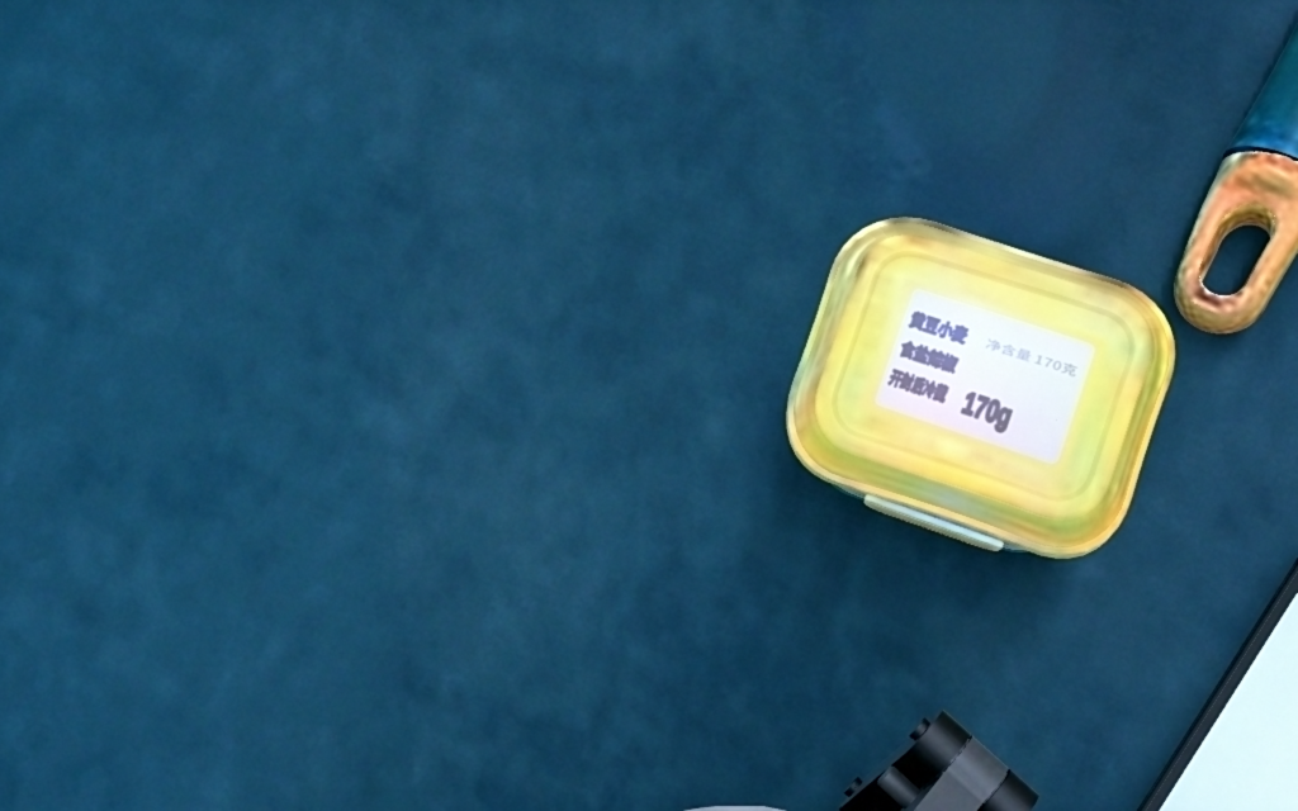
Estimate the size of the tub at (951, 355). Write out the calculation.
True size ≈ 8.9 cm
Edges: (810, 334), (1147, 446)
Size in the image = √((1147 - 810)² + (446 - 334)²) = 355 px
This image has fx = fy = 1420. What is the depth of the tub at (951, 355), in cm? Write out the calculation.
Distance from the camera = focal length × true size / size in the image = 1420 × 8.9 / 355 = 35.6 cm
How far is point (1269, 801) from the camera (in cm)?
39.3
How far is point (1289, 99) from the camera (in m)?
0.41
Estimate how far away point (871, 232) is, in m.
0.38
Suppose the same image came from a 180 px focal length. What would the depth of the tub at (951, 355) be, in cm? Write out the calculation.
Distance from the camera = focal length × true size / size in the image = 180 × 8.9 / 355 = 4.5 cm
